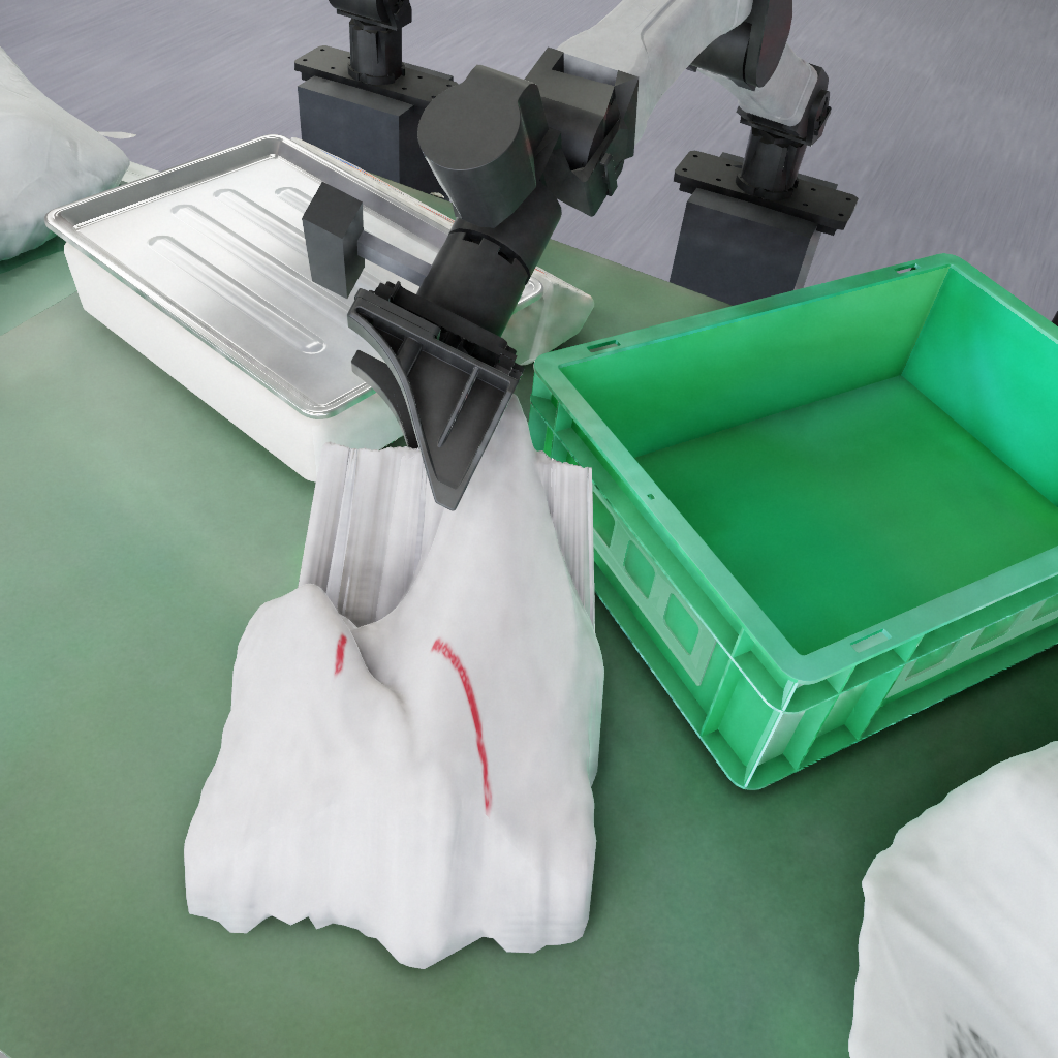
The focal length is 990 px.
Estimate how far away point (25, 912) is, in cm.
50.6
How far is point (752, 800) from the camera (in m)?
0.586
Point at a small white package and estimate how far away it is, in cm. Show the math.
Position in the image: (485, 729)
Endpoints: (385, 946), (409, 447)
Span in pixels = sqrt((409 - 385)^2 + (946 - 447)^2) = 500 px
Real span: about 27.6 cm
Depth = focal length * real span / span in pixels = 990 * 27.6 / 500 = 54.6 cm
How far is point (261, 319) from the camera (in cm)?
72.6
